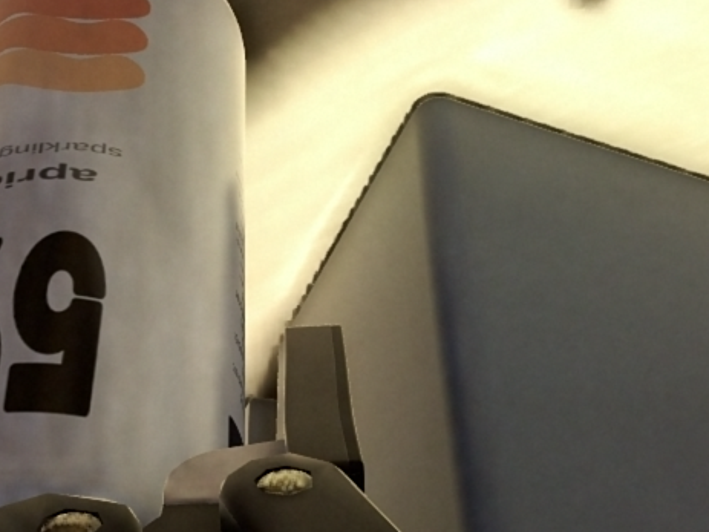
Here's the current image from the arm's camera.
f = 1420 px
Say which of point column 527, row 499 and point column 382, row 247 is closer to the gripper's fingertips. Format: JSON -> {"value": "point column 527, row 499"}
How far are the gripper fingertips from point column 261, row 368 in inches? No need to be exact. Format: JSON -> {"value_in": 8}
